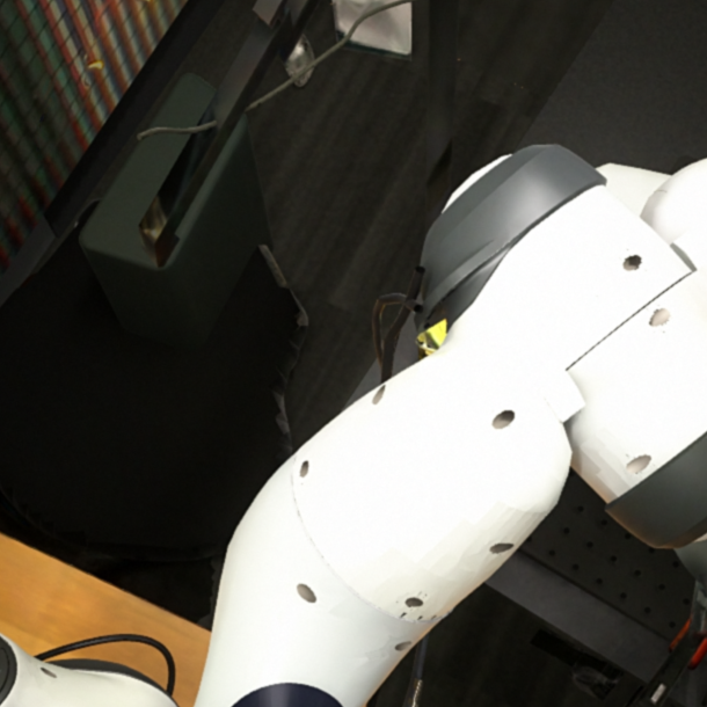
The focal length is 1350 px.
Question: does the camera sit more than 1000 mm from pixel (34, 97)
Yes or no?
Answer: yes

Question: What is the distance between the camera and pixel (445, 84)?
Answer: 1605 mm

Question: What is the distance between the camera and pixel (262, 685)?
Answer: 642 mm

